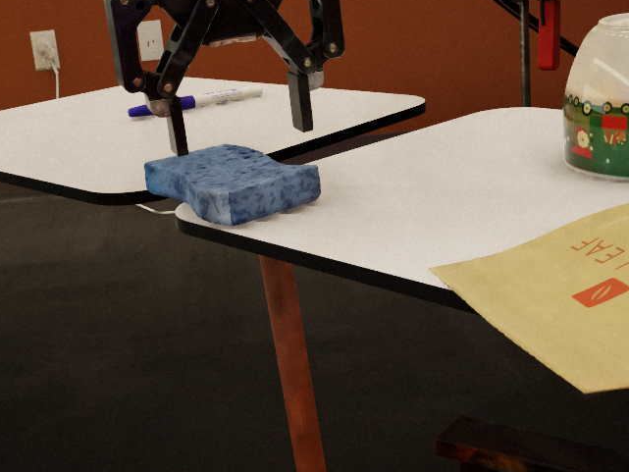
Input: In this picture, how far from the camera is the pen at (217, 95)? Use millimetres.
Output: 987 millimetres.
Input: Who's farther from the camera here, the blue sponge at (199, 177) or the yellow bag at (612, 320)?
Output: The blue sponge.
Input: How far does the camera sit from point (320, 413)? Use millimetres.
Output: 1713 millimetres.
